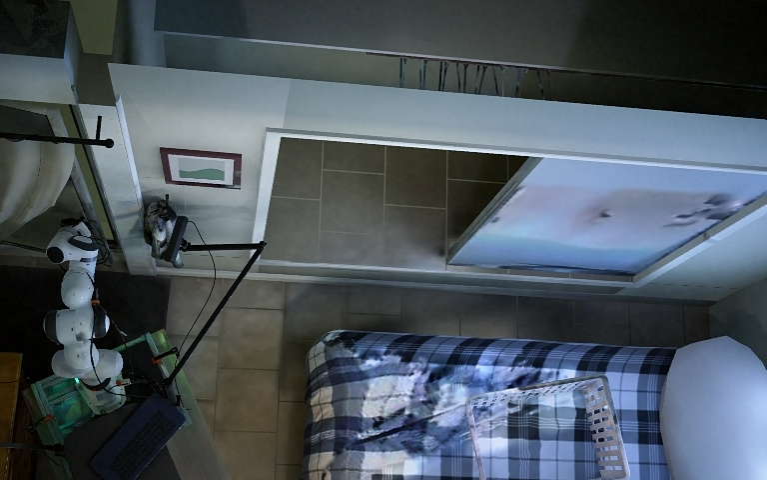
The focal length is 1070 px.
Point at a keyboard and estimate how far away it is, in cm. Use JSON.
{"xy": [150, 439], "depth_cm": 409.6}
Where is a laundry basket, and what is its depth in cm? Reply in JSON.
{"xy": [469, 407], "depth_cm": 432.7}
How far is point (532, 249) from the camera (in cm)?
475.7
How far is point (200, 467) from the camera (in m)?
4.304
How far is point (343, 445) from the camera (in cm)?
446.4
